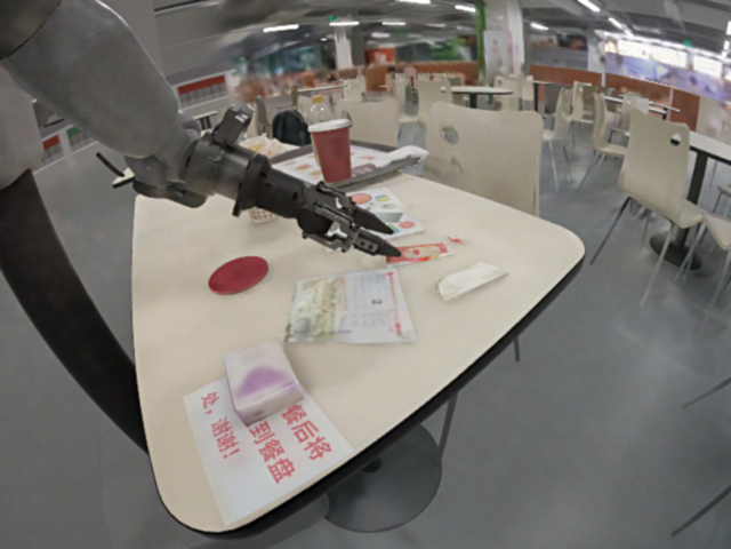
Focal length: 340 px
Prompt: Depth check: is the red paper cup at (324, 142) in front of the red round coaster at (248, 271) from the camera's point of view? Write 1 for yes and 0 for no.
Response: 0

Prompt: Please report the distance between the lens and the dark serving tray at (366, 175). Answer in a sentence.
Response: The dark serving tray at (366, 175) lies at roughly 66.5 cm from the camera.

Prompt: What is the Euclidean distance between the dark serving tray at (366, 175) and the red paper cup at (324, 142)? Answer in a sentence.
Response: The straight-line distance between the dark serving tray at (366, 175) and the red paper cup at (324, 142) is 10.7 cm.

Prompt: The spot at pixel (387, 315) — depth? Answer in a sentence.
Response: Measured from the camera, the spot at pixel (387, 315) is 33.9 cm away.

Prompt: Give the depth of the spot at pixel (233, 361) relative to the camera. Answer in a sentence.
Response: The spot at pixel (233, 361) sits 28.0 cm from the camera.

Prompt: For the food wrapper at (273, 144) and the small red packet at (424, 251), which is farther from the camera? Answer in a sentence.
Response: Of the food wrapper at (273, 144) and the small red packet at (424, 251), the camera is farther from the food wrapper.

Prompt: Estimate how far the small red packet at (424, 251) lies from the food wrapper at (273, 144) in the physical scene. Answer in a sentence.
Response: Between the food wrapper at (273, 144) and the small red packet at (424, 251), the distance is 71.3 cm.

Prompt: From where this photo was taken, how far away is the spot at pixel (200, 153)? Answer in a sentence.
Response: The camera depth at the spot at pixel (200, 153) is 31.1 cm.

